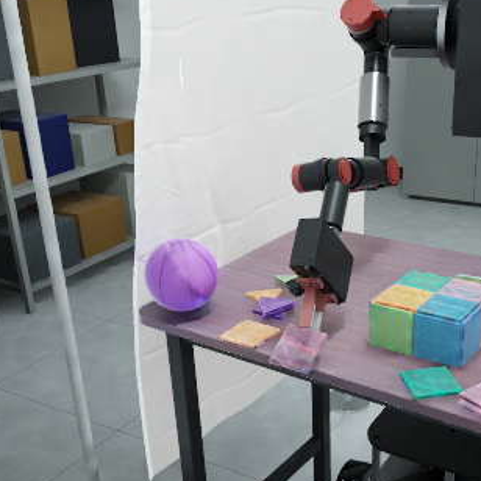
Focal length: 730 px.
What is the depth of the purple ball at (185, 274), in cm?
130.2
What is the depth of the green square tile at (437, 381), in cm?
113.2
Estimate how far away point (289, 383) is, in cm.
254.2
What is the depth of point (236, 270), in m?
1.528
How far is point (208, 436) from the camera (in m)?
2.264
